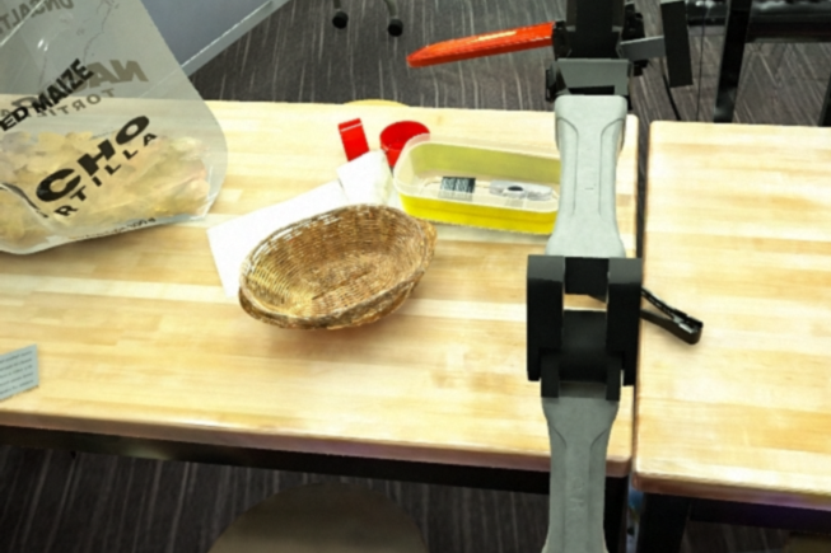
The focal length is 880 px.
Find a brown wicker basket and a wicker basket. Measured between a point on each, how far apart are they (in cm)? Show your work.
Brown wicker basket: at (293, 307), depth: about 106.3 cm
Wicker basket: at (367, 314), depth: about 100.6 cm
Difference in the image plane: about 9.8 cm
Depth difference = 106.3 - 100.6 = 5.7 cm
Distance = sqrt(difference in the image plane^2 + depth difference^2) = sqrt(9.8^2 + 5.7^2) = 11.3 cm
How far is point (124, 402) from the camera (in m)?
1.022
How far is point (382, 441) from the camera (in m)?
0.966
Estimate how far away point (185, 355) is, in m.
1.064
